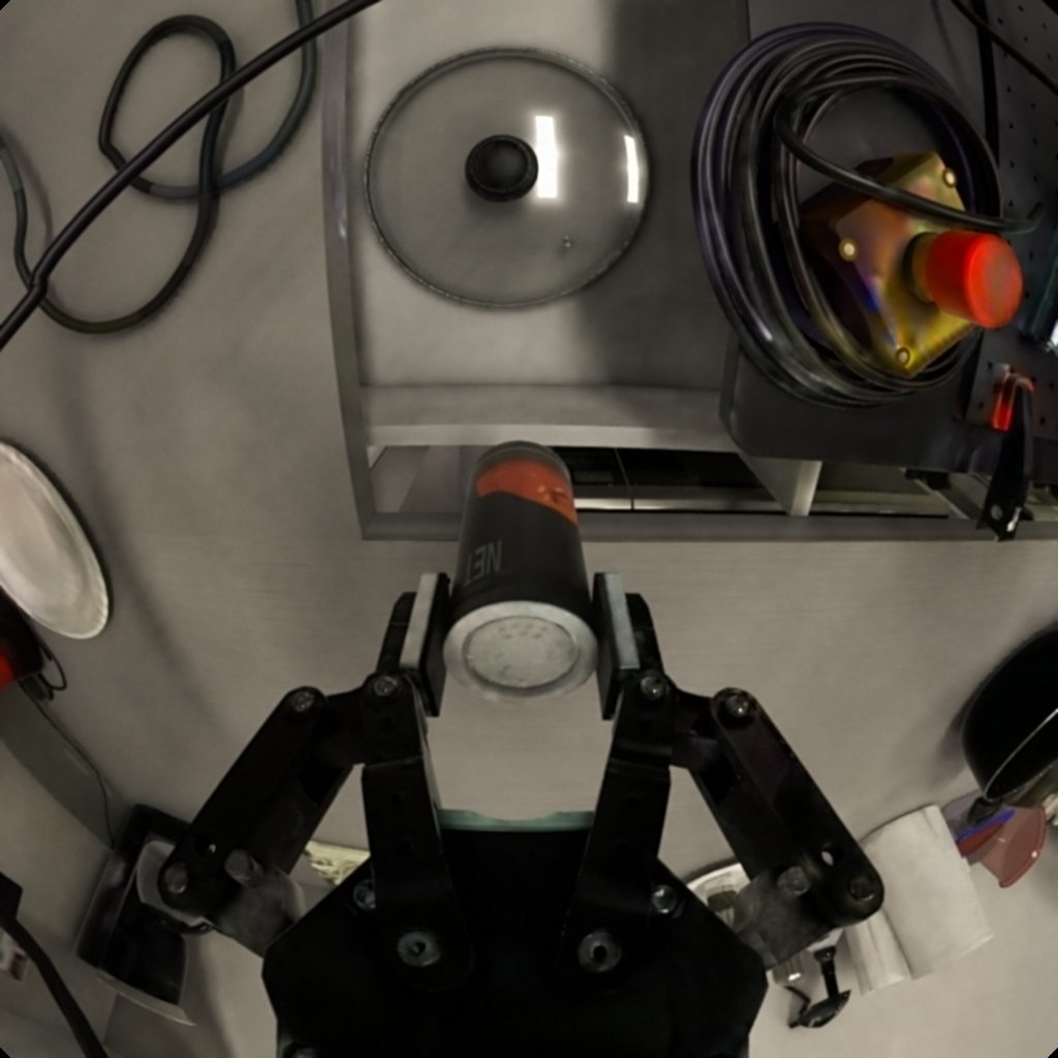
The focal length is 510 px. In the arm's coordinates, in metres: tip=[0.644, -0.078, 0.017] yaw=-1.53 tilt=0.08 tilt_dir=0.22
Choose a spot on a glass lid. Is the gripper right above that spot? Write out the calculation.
Glass lid: at (524, 128)
Spot straight below the gripper: (525, 488)
Error right in the image ≈ -0.006 m
Error up in the image ≈ 0.200 m
Image right, in the arm's axes = (cos(yaw), sin(yaw)) = (cos(-1.53), sin(-1.53)) = (0.041, -0.999)
Image up, in the arm's axes = (-sin(yaw), cos(yaw)) = (0.999, 0.041)
Move = error right * image right + error up * image up = -0.006 * (0.041, -0.999) + 0.200 * (0.999, 0.041) = (0.200, 0.014) m
Goal = tip + move = (0.644, -0.078) + (0.200, 0.014) = (0.844, -0.064) m
Length of the move = sqrt(0.200^2 + 0.014^2) = 0.200 m
Lined up (within 0.02 m)? 0.200 >= 0.02, so no
